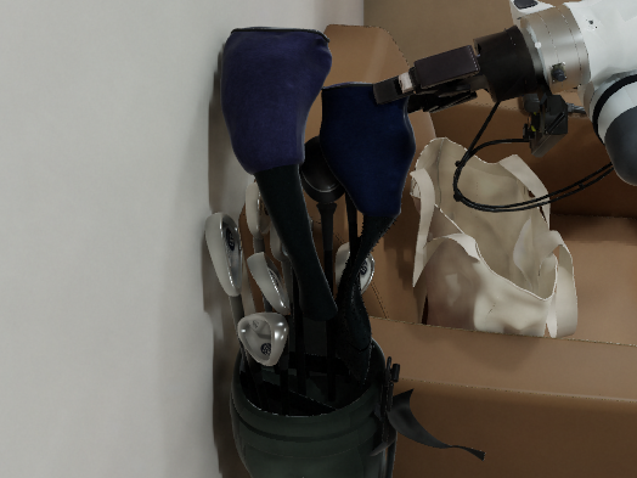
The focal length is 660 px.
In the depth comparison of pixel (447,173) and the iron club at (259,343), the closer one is the iron club at (259,343).
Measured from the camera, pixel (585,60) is 60.5cm away.
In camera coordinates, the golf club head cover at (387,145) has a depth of 64.2cm.
